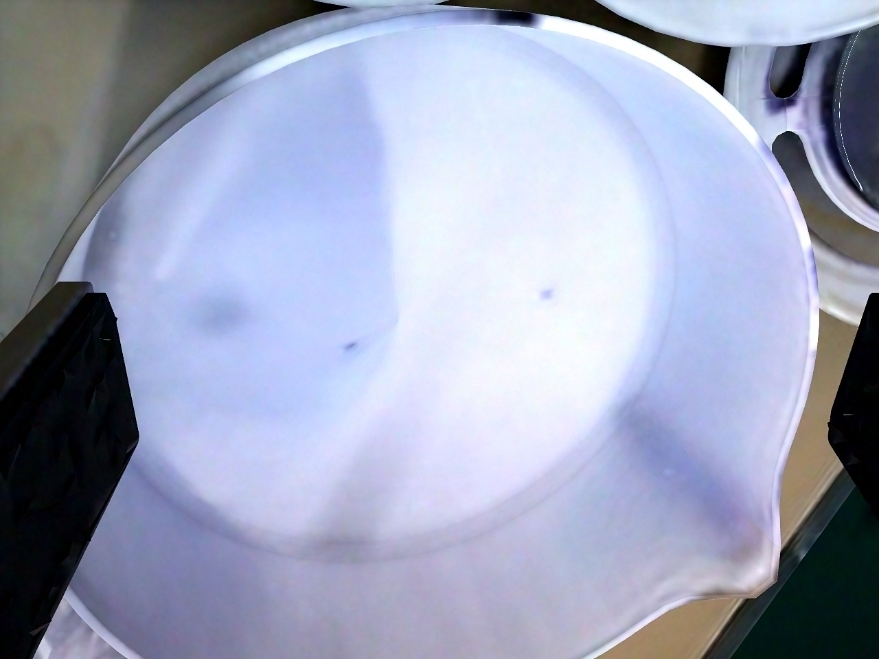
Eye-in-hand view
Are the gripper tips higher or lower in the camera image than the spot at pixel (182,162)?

Lower

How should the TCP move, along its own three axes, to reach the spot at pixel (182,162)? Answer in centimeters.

Left by 6.7 centimetres / down by 1.1 centimetres / forward by 10.6 centimetres

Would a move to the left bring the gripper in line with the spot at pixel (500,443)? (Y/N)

N

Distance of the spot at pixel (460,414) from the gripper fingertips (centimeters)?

About 15.4 centimetres

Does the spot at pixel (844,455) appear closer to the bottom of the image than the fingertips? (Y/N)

Y

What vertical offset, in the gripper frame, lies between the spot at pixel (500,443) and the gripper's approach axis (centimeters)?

Down by 11.0 centimetres

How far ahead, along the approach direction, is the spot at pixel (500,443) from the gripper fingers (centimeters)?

About 12.3 centimetres

